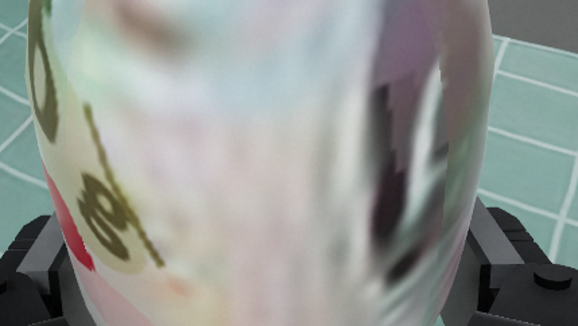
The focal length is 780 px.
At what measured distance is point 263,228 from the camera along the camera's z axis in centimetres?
8.7

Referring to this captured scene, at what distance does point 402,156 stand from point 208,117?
0.074 ft

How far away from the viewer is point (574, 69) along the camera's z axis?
1.274ft

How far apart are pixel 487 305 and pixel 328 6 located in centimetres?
6.3

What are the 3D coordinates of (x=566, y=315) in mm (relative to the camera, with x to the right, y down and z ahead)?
(35, 20, 103)

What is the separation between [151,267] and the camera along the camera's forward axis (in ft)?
0.312

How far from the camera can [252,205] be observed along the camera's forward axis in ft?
0.278

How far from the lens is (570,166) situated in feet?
1.135

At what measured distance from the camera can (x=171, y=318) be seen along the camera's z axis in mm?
102

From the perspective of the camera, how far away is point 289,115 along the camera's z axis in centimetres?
8.0

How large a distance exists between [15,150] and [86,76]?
283 millimetres

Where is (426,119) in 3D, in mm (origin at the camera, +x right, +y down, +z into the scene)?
(15, -5, 88)

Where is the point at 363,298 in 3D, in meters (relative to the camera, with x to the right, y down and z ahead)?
(0.009, 0.017, 0.100)

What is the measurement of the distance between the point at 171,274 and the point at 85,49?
0.030 metres

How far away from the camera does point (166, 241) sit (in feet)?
0.298

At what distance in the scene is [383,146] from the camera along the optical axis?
85mm

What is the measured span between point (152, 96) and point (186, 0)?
11 millimetres

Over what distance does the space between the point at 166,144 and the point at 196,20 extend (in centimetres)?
1.4
